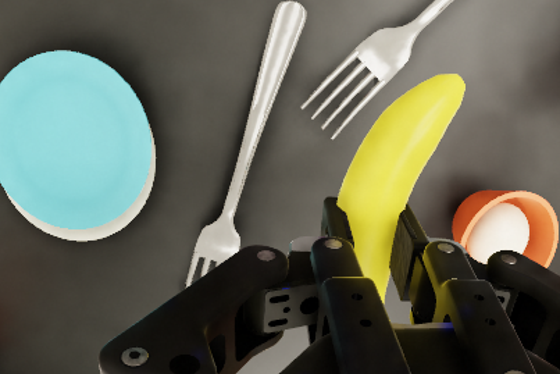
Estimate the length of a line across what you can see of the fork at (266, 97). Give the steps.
Physical size ~ 14.8 cm
Endpoints: (213, 259), (298, 2)
Apparent size = sqrt((298 - 213)**2 + (259 - 2)**2) = 271 px
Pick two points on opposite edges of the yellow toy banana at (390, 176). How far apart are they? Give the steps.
Physical size ~ 2.2 cm
Endpoints: (352, 161), (413, 185)
Apparent size = sqrt((413 - 352)**2 + (185 - 161)**2) = 66 px
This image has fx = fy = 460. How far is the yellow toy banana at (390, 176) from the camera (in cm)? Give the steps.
Distance = focal length * physical size / apparent size = 460 * 2.2 / 66 = 15.3 cm
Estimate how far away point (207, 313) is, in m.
0.096
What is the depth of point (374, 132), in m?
0.148
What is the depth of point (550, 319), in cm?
10.4
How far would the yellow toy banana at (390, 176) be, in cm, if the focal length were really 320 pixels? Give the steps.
Distance = focal length * physical size / apparent size = 320 * 2.2 / 66 = 10.7 cm
